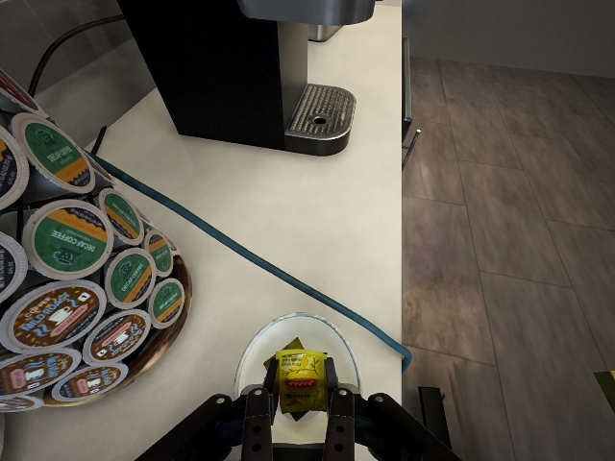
[request] how far is it the surface at [432, 240] to the cable at [279, 272]
Report lengths in millimeters.
[reply] about 1372 mm
[request] distance the surface at [164, 455] and the surface at [239, 64]
Report lengths in millimeters.
[reply] about 436 mm
[request] Depth of the surface at [349, 101] from the viewer, in millimeters?
[reply] about 519 mm
[request] i need the depth for the surface at [552, 275]
Report lengths in millimeters.
[reply] about 1292 mm
[request] Which is closest to the camera between the cable at [279, 272] and the surface at [164, 455]?
[reply] the surface at [164, 455]
[request] Find the real distance, not the image one, between the surface at [517, 289] and the surface at [327, 454]. Report lengths in millimeters.
[reply] about 1577 mm
[request] What distance separates the surface at [239, 64] from the camera, in millimeters?
[reply] about 368 mm
[request] What's the distance to the surface at [517, 289] from the camera position, in millimeters?
[reply] about 1243 mm
